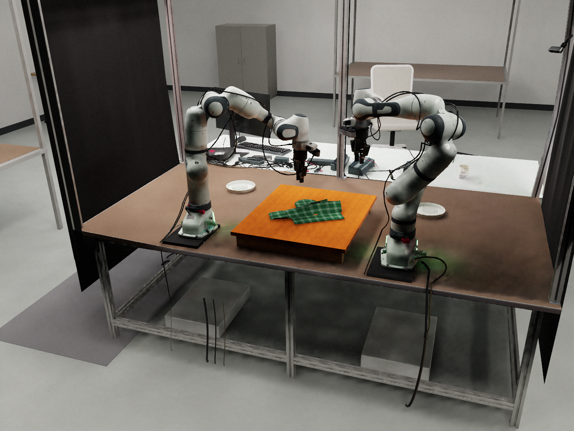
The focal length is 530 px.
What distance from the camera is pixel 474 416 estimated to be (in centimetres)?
257.5

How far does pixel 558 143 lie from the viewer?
9.367 feet

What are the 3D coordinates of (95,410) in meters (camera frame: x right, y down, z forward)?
(-0.953, 0.969, 2.657)

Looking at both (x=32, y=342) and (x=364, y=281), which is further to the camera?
(x=32, y=342)

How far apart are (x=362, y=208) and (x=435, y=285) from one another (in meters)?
0.693

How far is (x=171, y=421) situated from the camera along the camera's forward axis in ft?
8.461

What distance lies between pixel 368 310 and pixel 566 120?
61.82 inches

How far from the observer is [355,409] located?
2.633 m

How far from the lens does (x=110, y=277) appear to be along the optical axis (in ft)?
12.532

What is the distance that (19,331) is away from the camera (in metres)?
3.259

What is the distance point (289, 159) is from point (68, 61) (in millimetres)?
1710

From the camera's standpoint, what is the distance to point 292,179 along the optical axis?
353.8cm

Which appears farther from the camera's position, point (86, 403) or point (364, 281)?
point (86, 403)

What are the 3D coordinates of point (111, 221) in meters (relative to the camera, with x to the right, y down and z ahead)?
(-0.980, 0.034, 2.976)

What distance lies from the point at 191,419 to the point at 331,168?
6.113 feet

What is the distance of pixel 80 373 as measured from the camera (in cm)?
290.2

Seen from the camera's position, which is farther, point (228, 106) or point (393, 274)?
point (228, 106)
